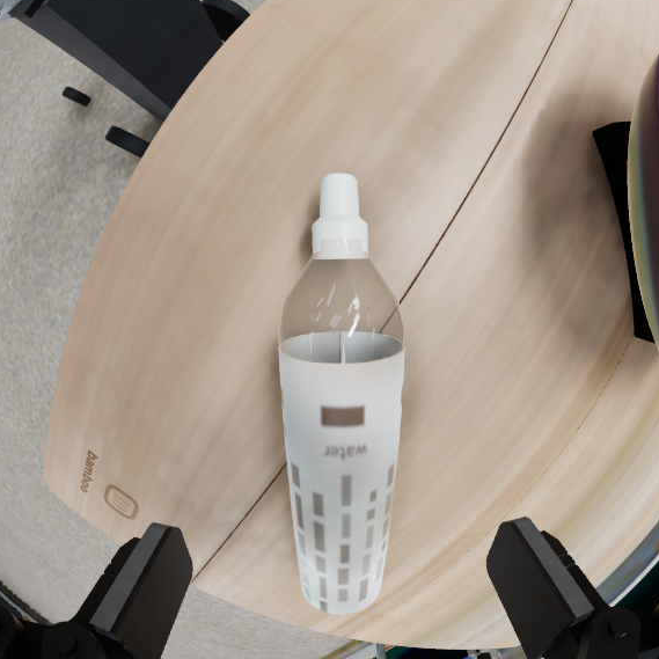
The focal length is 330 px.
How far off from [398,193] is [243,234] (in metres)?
0.07

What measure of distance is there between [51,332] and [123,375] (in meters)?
0.74

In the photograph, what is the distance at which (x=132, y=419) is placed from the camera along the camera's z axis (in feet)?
0.54

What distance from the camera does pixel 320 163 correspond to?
0.444 ft

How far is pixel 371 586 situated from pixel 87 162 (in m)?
0.86

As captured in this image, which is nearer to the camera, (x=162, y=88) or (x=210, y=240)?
(x=210, y=240)

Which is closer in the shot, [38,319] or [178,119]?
[178,119]

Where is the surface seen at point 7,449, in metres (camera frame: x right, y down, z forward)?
(-1.150, 0.450, 0.712)

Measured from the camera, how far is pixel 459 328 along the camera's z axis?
0.497 feet

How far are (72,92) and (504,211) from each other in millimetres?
853

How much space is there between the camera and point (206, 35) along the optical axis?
314 millimetres

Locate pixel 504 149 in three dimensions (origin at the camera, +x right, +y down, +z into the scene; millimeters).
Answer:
(89, -90, 132)

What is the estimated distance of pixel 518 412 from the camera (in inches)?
6.38

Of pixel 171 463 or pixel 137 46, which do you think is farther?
pixel 137 46

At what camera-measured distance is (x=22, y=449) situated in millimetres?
705

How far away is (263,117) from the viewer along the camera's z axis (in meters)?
0.13

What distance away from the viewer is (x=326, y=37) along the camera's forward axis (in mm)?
120
